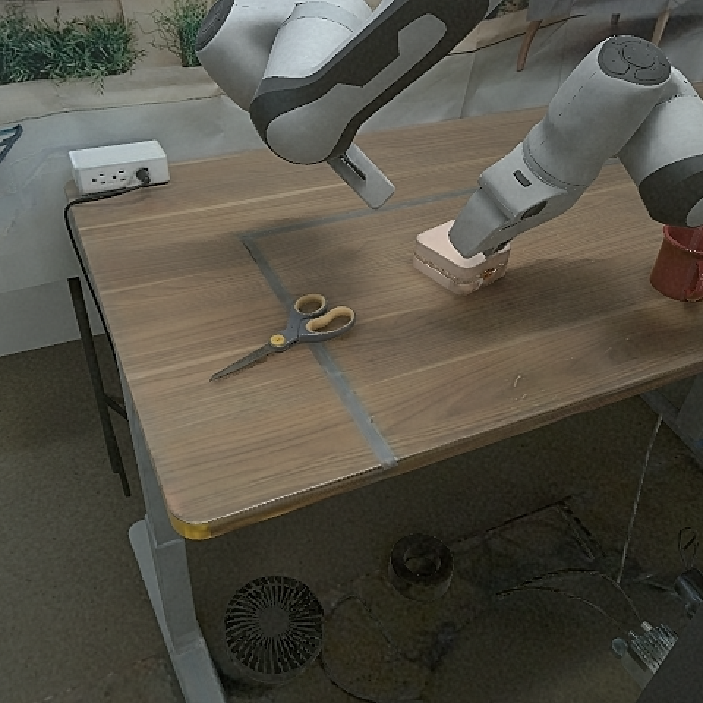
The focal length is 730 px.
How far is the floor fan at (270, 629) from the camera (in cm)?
144.6
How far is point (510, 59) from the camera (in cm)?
140.6
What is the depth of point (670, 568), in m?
1.67
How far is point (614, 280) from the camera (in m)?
1.01
